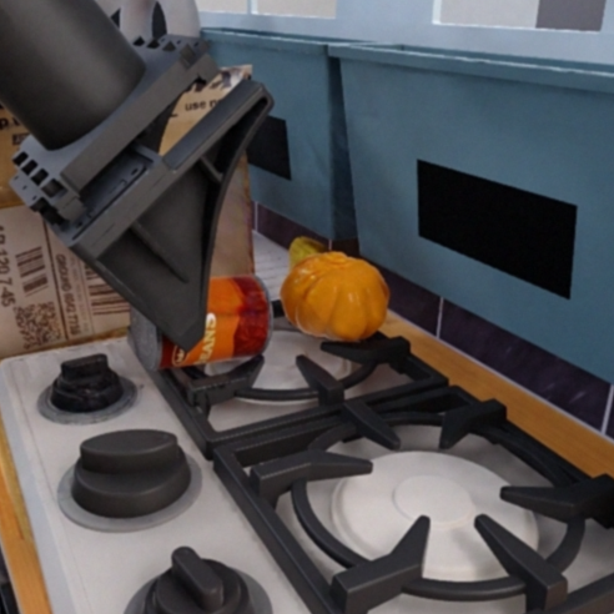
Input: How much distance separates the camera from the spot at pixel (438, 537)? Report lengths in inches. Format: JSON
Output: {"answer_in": 10.9}
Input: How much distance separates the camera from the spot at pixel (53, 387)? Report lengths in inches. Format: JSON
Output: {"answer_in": 14.4}
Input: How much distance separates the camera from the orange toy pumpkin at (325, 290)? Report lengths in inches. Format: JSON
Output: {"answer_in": 15.4}
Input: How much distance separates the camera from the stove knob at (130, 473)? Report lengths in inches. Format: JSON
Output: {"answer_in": 11.7}
